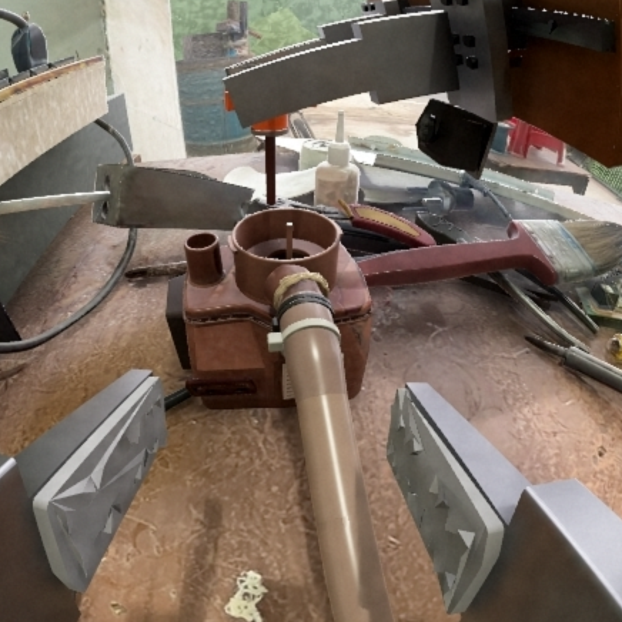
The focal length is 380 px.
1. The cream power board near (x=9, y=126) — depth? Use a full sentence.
The estimated depth of the cream power board near (x=9, y=126) from the camera is 0.145m.
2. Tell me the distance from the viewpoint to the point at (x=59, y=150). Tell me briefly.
Measured from the camera, the point at (x=59, y=150) is 0.255m away.
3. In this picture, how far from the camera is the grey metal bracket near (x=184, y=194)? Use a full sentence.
Measured from the camera, the grey metal bracket near (x=184, y=194) is 0.227m away.
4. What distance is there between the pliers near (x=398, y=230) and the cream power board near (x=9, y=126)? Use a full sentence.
Between the pliers near (x=398, y=230) and the cream power board near (x=9, y=126), the distance is 0.257m.
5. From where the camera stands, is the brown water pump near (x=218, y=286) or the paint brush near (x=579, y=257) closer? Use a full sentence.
Comparing how far the brown water pump near (x=218, y=286) and the paint brush near (x=579, y=257) are from the camera, the nearer is the brown water pump.
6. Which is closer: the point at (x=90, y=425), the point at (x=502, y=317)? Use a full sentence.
The point at (x=90, y=425) and the point at (x=502, y=317) differ in depth, and the closer of them is the point at (x=90, y=425).
